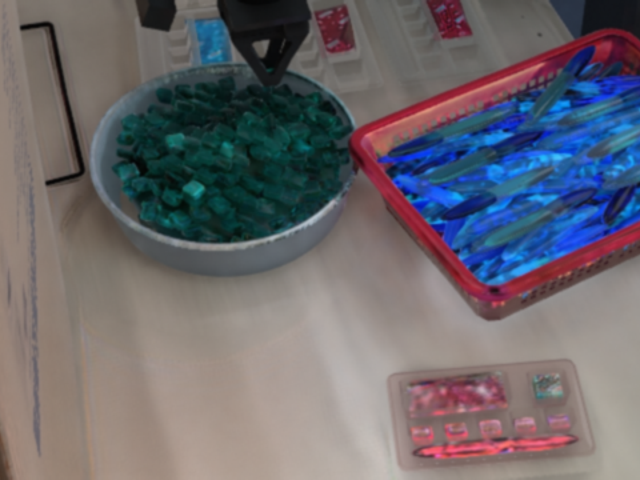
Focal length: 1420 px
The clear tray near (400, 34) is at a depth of 1.42 meters.
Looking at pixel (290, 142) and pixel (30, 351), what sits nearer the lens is pixel (30, 351).
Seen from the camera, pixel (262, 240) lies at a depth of 1.18 meters.
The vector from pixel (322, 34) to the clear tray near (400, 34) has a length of 0.08 meters.
